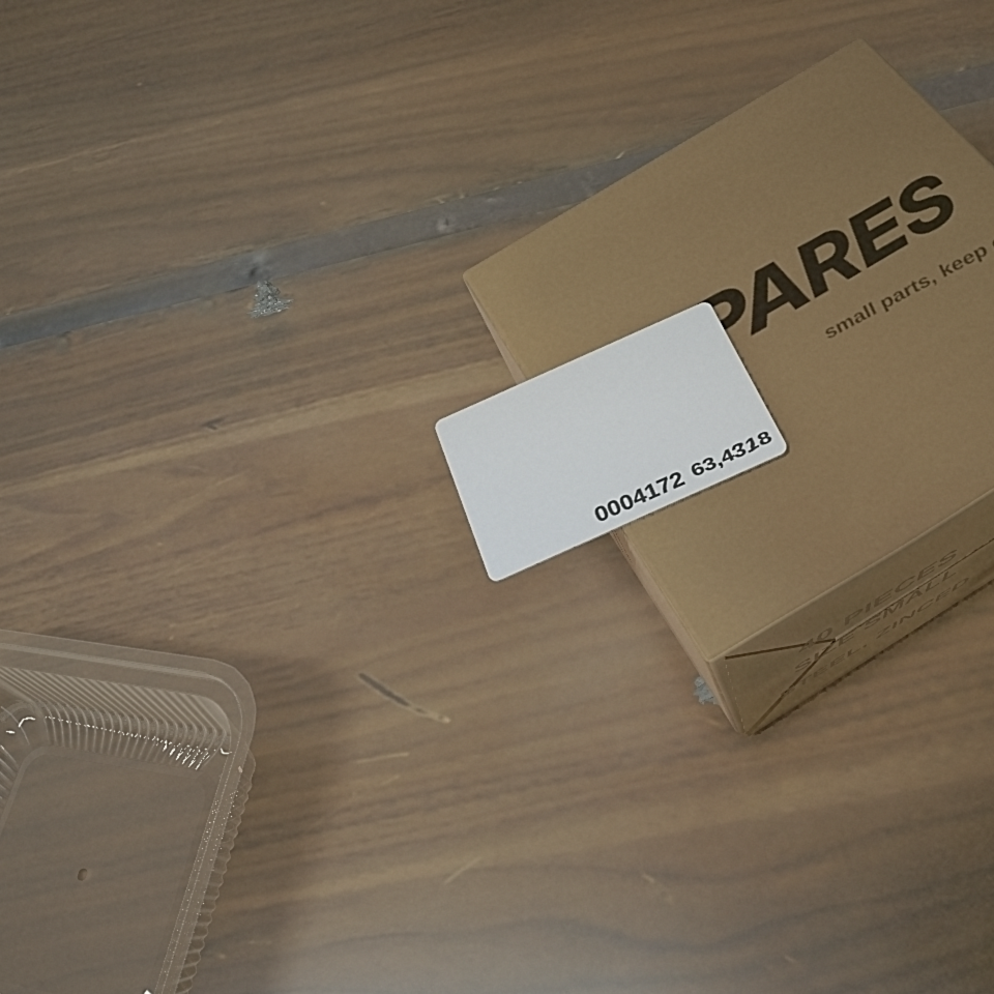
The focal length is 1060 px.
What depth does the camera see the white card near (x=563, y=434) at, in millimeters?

296

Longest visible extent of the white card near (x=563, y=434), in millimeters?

87

